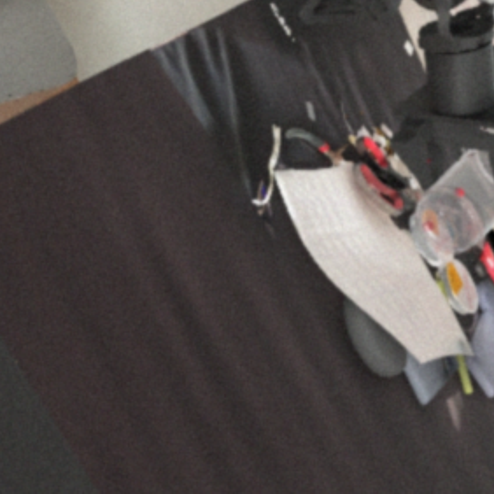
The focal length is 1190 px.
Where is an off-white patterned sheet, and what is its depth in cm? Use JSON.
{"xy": [354, 225], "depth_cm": 113.4}
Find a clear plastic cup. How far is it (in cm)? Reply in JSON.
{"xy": [465, 197], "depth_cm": 99.4}
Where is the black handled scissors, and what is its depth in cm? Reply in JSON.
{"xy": [363, 169], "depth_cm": 119.7}
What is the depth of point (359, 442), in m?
1.005
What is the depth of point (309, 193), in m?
1.098
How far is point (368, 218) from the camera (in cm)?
116.7
